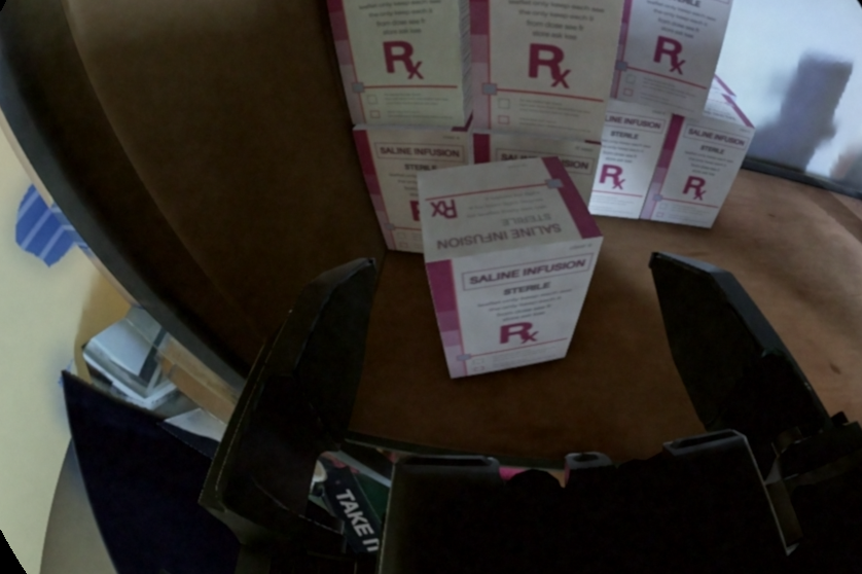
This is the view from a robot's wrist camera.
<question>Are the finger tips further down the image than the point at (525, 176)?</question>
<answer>yes</answer>
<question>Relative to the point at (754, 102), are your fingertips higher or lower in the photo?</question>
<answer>lower</answer>
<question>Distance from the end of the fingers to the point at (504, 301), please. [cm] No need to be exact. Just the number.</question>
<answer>7</answer>
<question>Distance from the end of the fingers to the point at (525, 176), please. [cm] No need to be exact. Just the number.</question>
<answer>8</answer>
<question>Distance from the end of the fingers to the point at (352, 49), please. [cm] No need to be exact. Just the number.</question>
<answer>17</answer>
